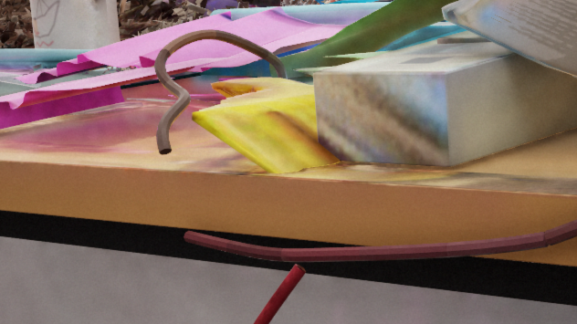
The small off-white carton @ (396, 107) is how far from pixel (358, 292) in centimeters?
78 centimeters
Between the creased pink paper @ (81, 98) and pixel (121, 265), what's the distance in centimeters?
74 centimeters
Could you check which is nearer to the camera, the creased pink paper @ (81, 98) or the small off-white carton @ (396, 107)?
the small off-white carton
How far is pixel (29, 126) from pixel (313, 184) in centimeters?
29 centimeters
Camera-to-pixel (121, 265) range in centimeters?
146 centimeters
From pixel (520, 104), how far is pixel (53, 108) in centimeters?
31 centimeters
